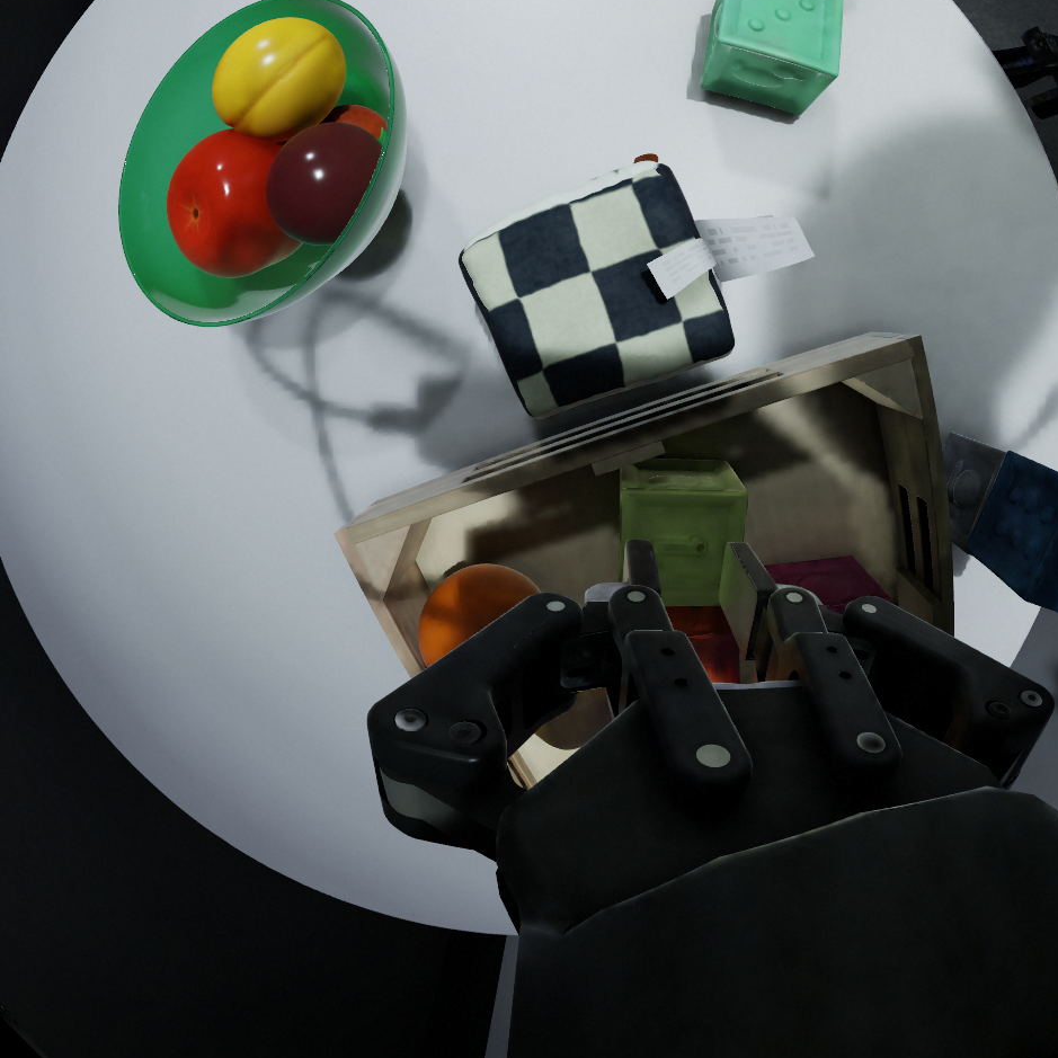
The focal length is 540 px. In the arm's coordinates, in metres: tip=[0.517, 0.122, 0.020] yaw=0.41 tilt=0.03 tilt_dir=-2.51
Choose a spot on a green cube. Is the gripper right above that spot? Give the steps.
Green cube: at (771, 37)
Spot straight below the gripper: (669, 509)
Offset right in the picture ≈ 0.034 m
Offset up in the picture ≈ 0.209 m
Picture right, in the arm's axes = (cos(yaw), sin(yaw)) = (cos(0.41), sin(0.41)) = (0.917, 0.399)
Picture up, in the arm's axes = (-sin(yaw), cos(yaw)) = (-0.399, 0.917)
Move = offset right × picture right + offset up × picture up = 0.034 × (0.917, 0.399) + 0.209 × (-0.399, 0.917) = (-0.052, 0.205) m
Target = tip + move = (0.517, 0.122) + (-0.052, 0.205) = (0.465, 0.327) m
Length of the move = √((-0.052)² + 0.205²) = 0.211 m
Lined up (within 0.02 m)? 0.211 ≥ 0.02, so no
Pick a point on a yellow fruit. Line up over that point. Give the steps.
Yellow fruit: at (254, 77)
Spot straight below the gripper: (669, 509)
Offset right in the picture ≈ -0.172 m
Offset up in the picture ≈ 0.181 m
Picture right, in the arm's axes = (cos(yaw), sin(yaw)) = (cos(0.41), sin(0.41)) = (0.917, 0.399)
Picture up, in the arm's axes = (-sin(yaw), cos(yaw)) = (-0.399, 0.917)
Move = offset right × picture right + offset up × picture up = -0.172 × (0.917, 0.399) + 0.181 × (-0.399, 0.917) = (-0.230, 0.097) m
Target = tip + move = (0.517, 0.122) + (-0.230, 0.097) = (0.287, 0.219) m
Length of the move = √((-0.230)² + 0.097²) = 0.250 m
Lined up before the move (within 0.02 m)? 0.250 ≥ 0.02, so no
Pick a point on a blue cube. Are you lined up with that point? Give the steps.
Blue cube: at (1022, 544)
Spot straight below the gripper: (669, 509)
Offset right in the picture ≈ 0.160 m
Offset up in the picture ≈ 0.004 m
Picture right, in the arm's axes = (cos(yaw), sin(yaw)) = (cos(0.41), sin(0.41)) = (0.917, 0.399)
Picture up, in the arm's axes = (-sin(yaw), cos(yaw)) = (-0.399, 0.917)
Move = offset right × picture right + offset up × picture up = 0.160 × (0.917, 0.399) + 0.004 × (-0.399, 0.917) = (0.145, 0.068) m
Target = tip + move = (0.517, 0.122) + (0.145, 0.068) = (0.662, 0.190) m
Length of the move = √(0.145² + 0.068²) = 0.160 m
Lined up (within 0.02 m)? 0.160 ≥ 0.02, so no
